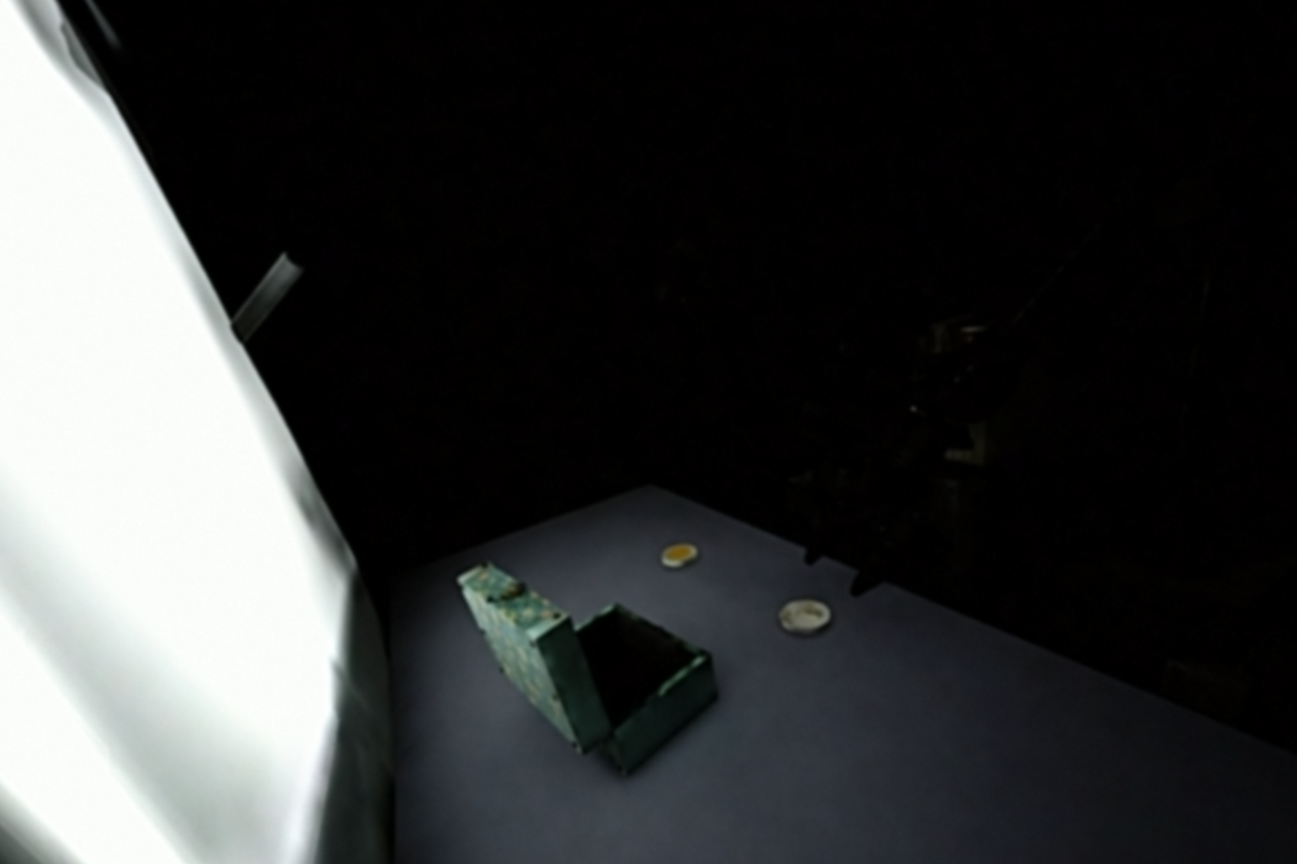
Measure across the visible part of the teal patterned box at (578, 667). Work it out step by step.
Actual size ≈ 23.5 cm
Edges: (472, 610), (687, 725)
Apparent size = √((687 - 472)² + (725 - 610)²) = 244 px
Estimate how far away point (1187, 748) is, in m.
0.359
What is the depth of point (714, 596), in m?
0.667
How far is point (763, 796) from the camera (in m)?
0.389
